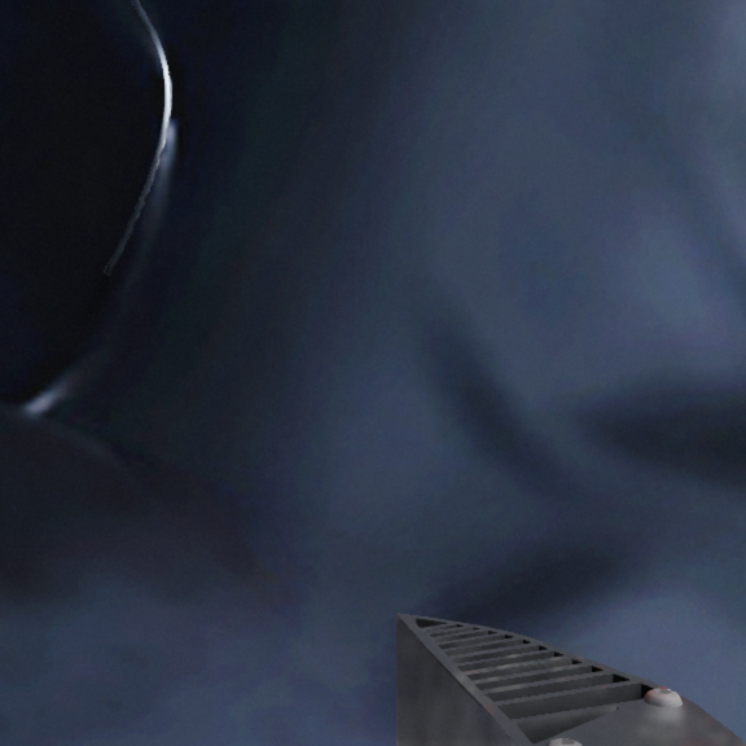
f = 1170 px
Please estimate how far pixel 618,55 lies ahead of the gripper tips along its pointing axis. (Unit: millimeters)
23 mm
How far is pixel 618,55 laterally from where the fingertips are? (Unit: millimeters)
78 mm right
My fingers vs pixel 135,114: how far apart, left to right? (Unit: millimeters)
5 mm left
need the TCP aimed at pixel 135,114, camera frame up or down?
up
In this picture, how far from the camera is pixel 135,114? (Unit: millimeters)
206 mm
